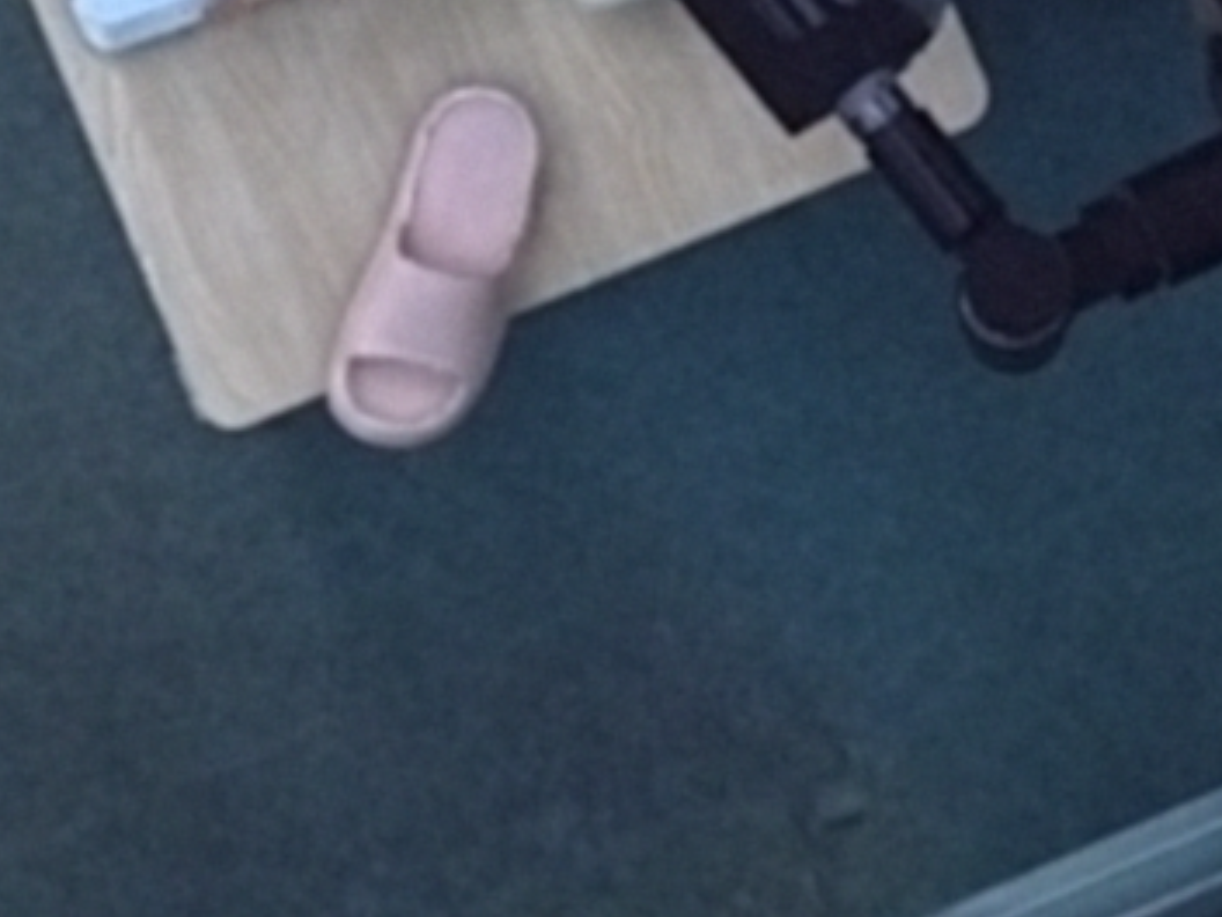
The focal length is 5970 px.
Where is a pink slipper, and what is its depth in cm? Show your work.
Location: (487, 144)
Opposite edges: (380, 443), (512, 97)
Apparent size = √((512 - 380)² + (443 - 97)²) = 370 px
True size ≈ 26.1 cm
Depth = focal length · true size / apparent size = 5970 · 26.1 / 370 = 421.1 cm
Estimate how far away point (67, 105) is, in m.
4.845
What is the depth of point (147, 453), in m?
4.810
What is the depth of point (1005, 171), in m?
4.868
